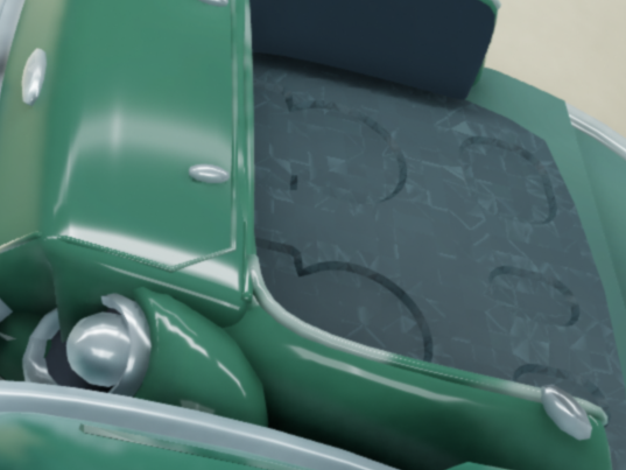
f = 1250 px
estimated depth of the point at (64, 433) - 15.8 cm
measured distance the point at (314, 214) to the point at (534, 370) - 5.3 cm
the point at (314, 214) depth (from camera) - 26.1 cm
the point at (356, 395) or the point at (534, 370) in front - the point at (356, 395)
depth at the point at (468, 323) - 25.7 cm
